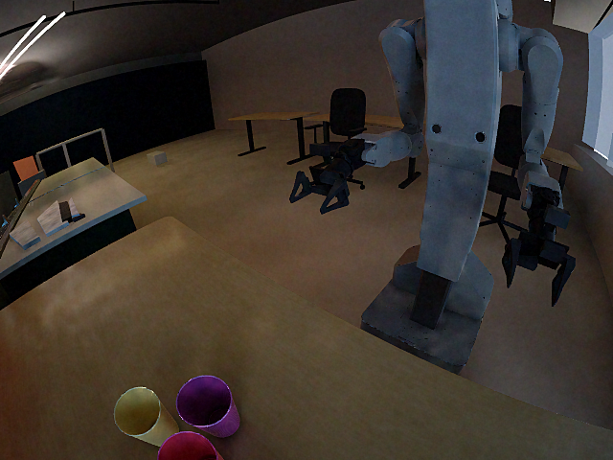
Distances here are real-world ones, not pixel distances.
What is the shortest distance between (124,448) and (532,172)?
0.964 meters

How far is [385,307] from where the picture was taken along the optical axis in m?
1.127

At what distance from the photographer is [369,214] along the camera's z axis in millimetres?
2435

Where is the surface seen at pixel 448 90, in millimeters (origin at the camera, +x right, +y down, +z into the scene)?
(352, -345, 538)

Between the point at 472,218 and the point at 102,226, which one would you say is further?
the point at 102,226

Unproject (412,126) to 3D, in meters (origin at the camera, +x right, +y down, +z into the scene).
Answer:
(0.404, -0.396, 0.918)

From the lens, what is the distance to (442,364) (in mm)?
853

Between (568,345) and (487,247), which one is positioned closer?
(568,345)

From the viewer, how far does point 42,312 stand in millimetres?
470

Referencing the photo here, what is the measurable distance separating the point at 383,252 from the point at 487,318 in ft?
2.898

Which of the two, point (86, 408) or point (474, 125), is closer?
point (86, 408)

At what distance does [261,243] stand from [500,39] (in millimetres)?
1984

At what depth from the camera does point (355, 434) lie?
11.32 inches

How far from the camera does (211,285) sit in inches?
23.01

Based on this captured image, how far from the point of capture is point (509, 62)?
450 millimetres

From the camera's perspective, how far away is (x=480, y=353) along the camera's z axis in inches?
42.14

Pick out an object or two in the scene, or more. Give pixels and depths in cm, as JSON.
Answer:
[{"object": "purple plastic cup", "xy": [202, 412], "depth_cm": 30.8}, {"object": "pale yellow plastic cup", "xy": [138, 415], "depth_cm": 27.2}]

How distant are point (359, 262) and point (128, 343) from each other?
158.2cm
